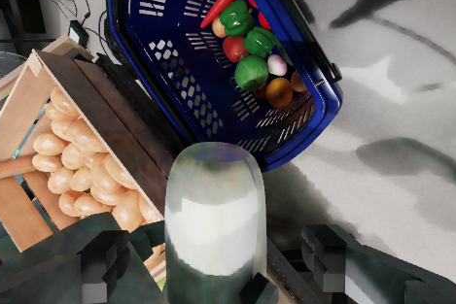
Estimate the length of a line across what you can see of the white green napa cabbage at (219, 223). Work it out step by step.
Actual size ≈ 6.1 cm
Endpoints: (164, 223), (266, 223)
Size in pixels = 266 - 164 = 102 px
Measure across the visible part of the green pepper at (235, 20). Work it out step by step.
Actual size ≈ 9.1 cm
Endpoints: (224, 30), (250, 7)
Size in pixels = √((250 - 224)² + (30 - 7)²) = 35 px
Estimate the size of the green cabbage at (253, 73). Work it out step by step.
Actual size ≈ 9.5 cm
Endpoints: (237, 65), (266, 80)
Size in pixels = √((266 - 237)² + (80 - 65)²) = 33 px
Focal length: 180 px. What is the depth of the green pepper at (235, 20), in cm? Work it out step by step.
Distance from the camera = focal length × actual size / size in pixels = 180 × 9.1 / 35 = 46.8 cm
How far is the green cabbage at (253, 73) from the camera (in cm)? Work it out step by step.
Distance from the camera = focal length × actual size / size in pixels = 180 × 9.5 / 33 = 51.8 cm
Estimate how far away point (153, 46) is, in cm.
86.0
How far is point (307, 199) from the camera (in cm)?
72.5
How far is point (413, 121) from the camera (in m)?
0.46
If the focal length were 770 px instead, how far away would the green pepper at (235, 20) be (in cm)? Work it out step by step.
Distance from the camera = focal length × actual size / size in pixels = 770 × 9.1 / 35 = 200.2 cm
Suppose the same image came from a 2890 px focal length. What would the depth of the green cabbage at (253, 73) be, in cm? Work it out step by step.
Distance from the camera = focal length × actual size / size in pixels = 2890 × 9.5 / 33 = 832.0 cm
